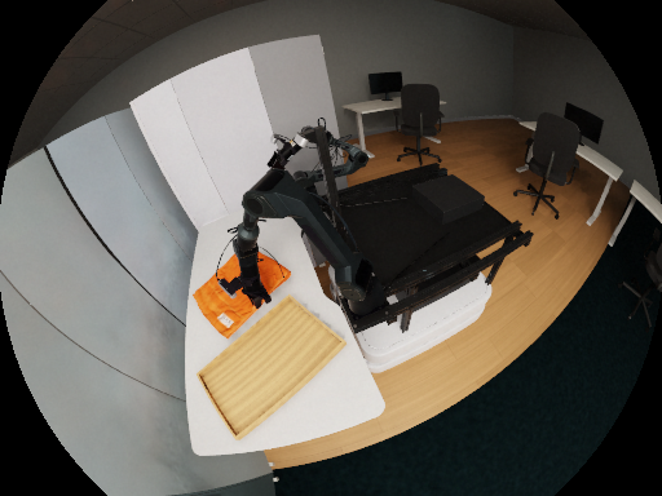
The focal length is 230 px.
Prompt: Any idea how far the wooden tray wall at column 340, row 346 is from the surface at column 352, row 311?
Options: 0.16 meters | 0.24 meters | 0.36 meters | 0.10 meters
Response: 0.10 meters

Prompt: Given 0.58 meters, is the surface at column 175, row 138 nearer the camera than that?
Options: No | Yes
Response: No

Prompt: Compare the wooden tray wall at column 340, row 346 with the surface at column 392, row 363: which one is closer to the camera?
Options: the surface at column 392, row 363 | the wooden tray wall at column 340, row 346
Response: the wooden tray wall at column 340, row 346

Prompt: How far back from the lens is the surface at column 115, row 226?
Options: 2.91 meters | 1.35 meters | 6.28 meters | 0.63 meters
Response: 0.63 meters

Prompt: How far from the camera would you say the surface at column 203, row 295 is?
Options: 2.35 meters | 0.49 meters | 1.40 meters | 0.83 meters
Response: 0.83 meters

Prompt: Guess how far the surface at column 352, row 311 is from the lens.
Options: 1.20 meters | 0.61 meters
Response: 0.61 meters

